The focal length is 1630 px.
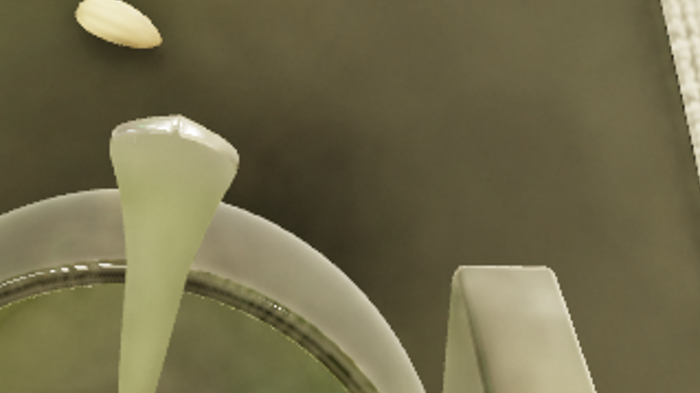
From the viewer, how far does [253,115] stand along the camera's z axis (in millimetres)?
326

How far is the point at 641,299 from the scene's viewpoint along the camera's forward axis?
0.335 metres

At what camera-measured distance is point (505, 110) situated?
0.331 meters

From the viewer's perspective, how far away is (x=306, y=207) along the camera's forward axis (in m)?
0.328

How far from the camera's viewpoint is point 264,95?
326mm

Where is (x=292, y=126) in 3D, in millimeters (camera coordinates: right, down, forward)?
(-11, -14, 327)

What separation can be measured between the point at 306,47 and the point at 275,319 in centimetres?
11.9

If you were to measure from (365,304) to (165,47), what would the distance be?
0.092 m

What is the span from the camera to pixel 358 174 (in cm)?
32.9

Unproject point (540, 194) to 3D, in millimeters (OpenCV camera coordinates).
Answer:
(38, 0, 333)

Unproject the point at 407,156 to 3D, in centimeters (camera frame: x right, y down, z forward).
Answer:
(1.1, -0.8, 33.0)

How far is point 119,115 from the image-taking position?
0.324 m

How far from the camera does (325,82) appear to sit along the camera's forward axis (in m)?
0.327

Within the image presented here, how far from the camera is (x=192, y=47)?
325 millimetres
